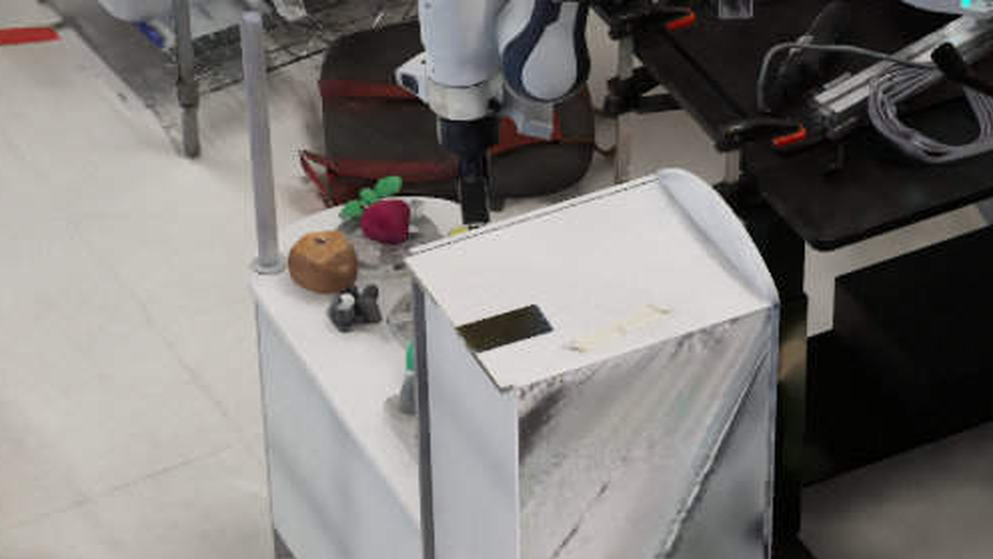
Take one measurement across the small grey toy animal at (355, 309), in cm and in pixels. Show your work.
Physical size ≈ 6.1 cm
Edge pixels: (326, 313), (378, 306)
Size in pixels = √((378 - 326)² + (313 - 306)²) = 52 px
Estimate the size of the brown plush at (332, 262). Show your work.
Physical size ≈ 8.2 cm
Edge pixels: (288, 262), (357, 262)
Size in pixels = 357 - 288 = 69 px
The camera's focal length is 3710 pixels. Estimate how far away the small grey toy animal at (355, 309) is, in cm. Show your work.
Distance = focal length · physical size / size in pixels = 3710 · 6.1 / 52 = 435.2 cm
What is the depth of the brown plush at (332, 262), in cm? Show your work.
Distance = focal length · physical size / size in pixels = 3710 · 8.2 / 69 = 440.9 cm
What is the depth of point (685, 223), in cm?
388.9
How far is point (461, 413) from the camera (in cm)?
390.7
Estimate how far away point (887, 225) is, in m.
4.097
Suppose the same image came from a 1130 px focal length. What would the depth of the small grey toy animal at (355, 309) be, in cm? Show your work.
Distance = focal length · physical size / size in pixels = 1130 · 6.1 / 52 = 132.6 cm
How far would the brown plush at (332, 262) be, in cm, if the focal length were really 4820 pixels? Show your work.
Distance = focal length · physical size / size in pixels = 4820 · 8.2 / 69 = 572.8 cm
